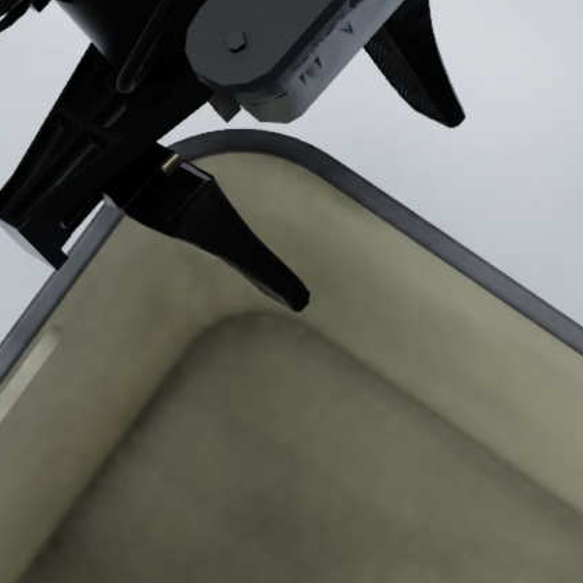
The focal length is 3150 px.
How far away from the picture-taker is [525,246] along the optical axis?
1156 millimetres

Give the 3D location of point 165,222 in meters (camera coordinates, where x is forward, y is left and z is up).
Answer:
(0.868, 0.035, 0.019)

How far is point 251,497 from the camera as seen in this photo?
1140mm

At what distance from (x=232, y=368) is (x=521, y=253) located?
0.374 feet

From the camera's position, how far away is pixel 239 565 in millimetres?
1136

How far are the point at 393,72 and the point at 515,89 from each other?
239 mm

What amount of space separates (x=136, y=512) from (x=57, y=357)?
162 mm

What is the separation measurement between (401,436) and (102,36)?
321mm

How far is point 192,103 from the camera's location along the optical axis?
0.860m

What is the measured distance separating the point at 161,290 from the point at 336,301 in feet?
0.213

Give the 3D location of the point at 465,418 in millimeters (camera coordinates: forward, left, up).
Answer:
(1115, -62, -45)

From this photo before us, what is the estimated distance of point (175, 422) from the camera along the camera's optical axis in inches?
45.10

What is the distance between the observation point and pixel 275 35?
2.588 ft

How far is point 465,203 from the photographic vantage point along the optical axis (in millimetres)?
1160

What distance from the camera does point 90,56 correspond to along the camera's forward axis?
896mm

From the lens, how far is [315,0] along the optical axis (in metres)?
0.790

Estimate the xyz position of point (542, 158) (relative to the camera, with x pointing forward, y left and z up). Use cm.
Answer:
(116.2, -9.2, 4.9)
